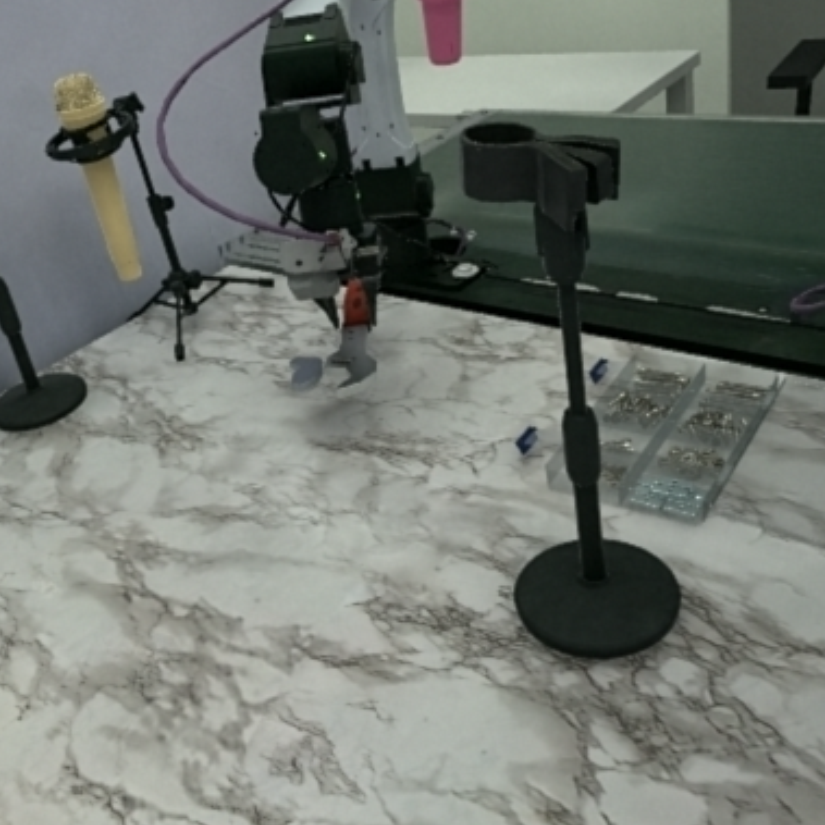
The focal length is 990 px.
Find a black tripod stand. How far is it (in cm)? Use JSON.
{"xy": [177, 281], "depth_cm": 119.7}
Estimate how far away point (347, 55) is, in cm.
86.0
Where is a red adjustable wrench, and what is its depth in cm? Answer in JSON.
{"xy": [347, 360], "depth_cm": 91.5}
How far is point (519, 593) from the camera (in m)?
0.688
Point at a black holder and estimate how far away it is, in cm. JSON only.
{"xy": [25, 412], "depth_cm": 107.1}
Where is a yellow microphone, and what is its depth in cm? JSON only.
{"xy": [122, 238], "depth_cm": 109.8}
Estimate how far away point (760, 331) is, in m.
0.956
